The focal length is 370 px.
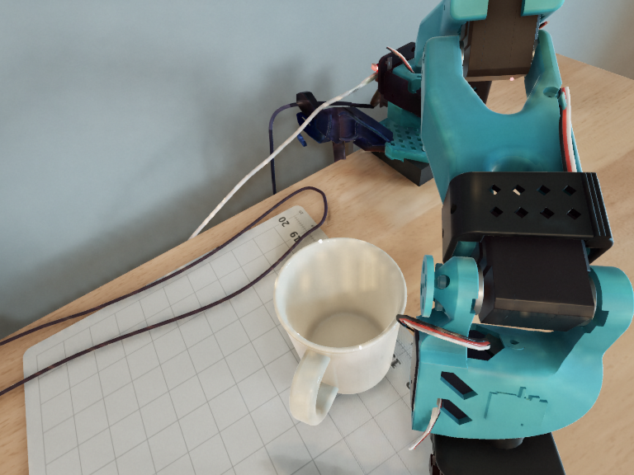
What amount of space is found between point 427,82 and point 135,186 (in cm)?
37.9

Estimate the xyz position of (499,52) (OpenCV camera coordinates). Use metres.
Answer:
(0.091, -0.094, 0.194)

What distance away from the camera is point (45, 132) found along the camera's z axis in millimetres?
353

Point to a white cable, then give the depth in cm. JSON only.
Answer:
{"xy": [264, 162], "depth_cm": 37.7}

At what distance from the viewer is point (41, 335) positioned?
1.116ft

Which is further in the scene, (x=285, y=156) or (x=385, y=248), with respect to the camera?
(x=285, y=156)

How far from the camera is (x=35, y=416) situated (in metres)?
0.29

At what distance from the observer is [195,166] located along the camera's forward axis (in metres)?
0.47

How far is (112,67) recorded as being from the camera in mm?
352

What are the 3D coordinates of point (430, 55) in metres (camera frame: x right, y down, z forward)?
(0.059, -0.095, 0.197)

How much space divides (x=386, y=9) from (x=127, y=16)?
0.32 metres

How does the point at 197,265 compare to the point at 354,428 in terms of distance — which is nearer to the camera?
the point at 354,428

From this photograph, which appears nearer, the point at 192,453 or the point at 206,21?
the point at 192,453

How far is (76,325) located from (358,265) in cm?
28.1

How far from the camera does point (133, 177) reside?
435 millimetres

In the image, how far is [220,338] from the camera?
1.039ft

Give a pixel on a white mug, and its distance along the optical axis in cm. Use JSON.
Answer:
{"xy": [328, 308], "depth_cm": 30.7}

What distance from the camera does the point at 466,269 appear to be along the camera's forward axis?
0.14 m

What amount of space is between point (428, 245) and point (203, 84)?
303 millimetres
